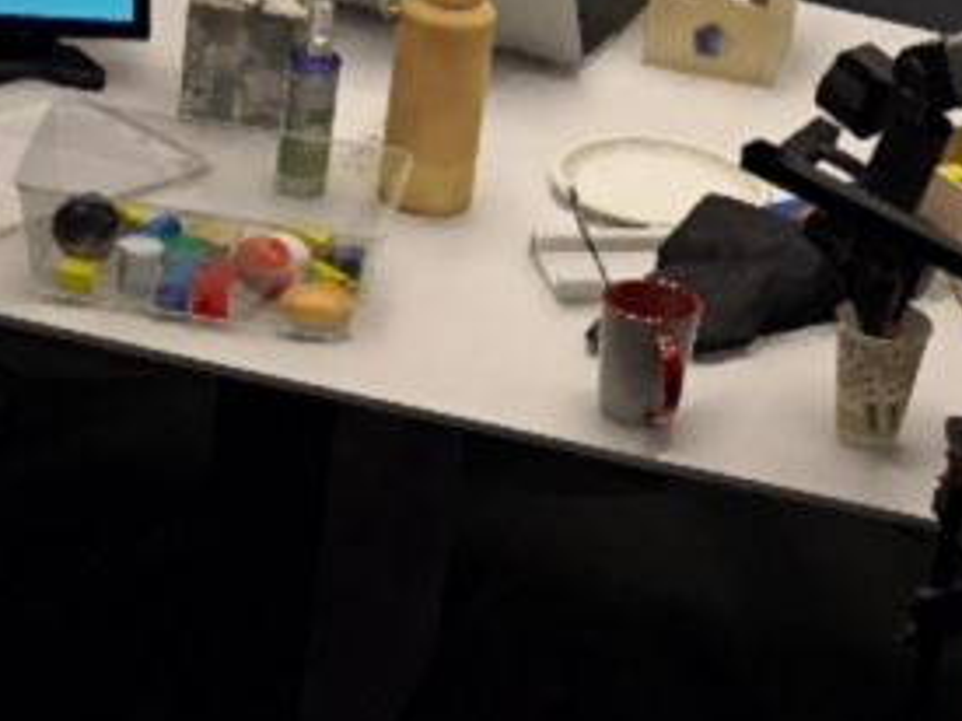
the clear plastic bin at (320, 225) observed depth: 14 feet.
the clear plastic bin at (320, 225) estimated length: 1 foot.
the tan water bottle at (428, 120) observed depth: 15 feet.
